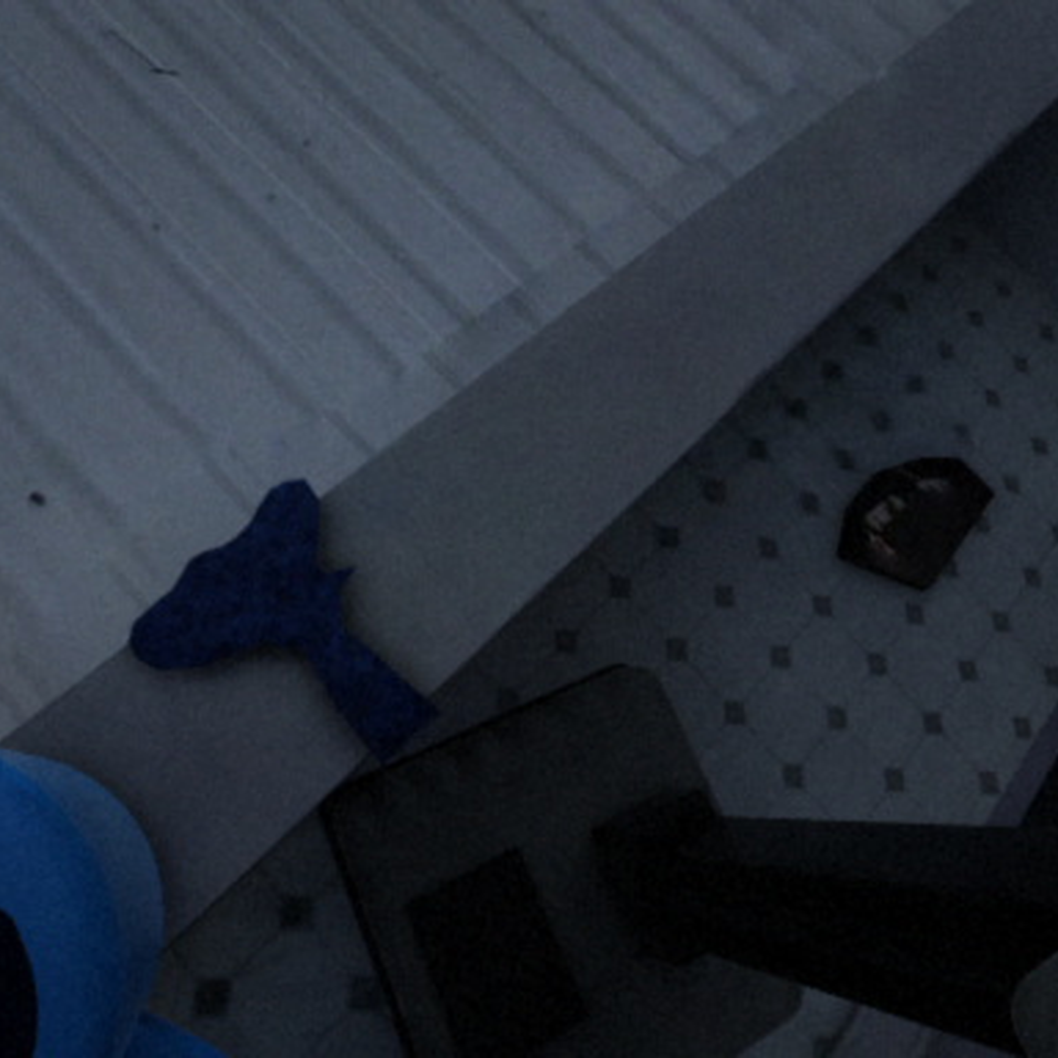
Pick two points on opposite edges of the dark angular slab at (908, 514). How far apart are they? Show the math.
True size ≈ 21.3 cm
Edge pixels: (865, 485), (958, 548)
Size in pixels = √((958 − 865)² + (548 − 485)²) = 112 px
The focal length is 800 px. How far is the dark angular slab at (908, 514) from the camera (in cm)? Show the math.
Depth = focal length × true size ÷ size in pixels = 800 × 21.3 ÷ 112 = 152.1 cm
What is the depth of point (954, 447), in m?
1.601
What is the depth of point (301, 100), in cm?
167.1
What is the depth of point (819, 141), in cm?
53.5
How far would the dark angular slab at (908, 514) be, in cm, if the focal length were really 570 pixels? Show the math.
Depth = focal length × true size ÷ size in pixels = 570 × 21.3 ÷ 112 = 108.4 cm
